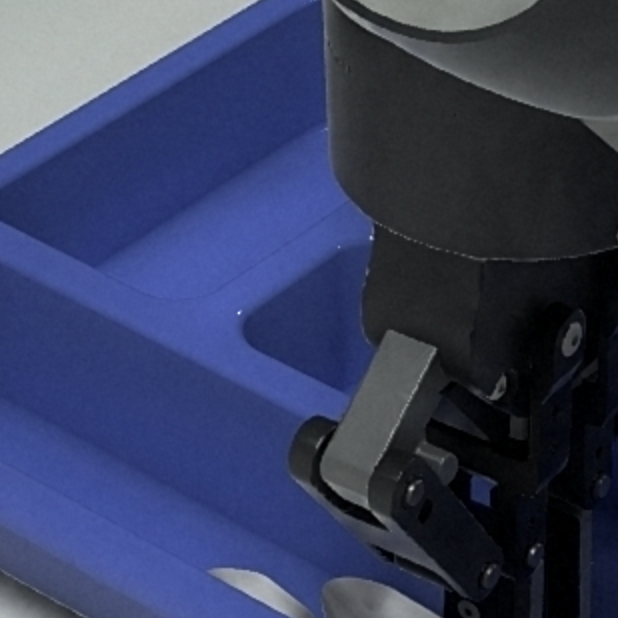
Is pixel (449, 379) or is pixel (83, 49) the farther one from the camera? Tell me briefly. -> Looks like pixel (83, 49).
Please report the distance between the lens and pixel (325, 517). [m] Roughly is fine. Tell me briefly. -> Depth: 0.68 meters.
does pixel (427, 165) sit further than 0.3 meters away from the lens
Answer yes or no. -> yes
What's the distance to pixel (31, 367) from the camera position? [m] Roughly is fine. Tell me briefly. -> About 0.73 meters from the camera.
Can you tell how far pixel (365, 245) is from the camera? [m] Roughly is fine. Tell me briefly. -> About 0.73 meters from the camera.
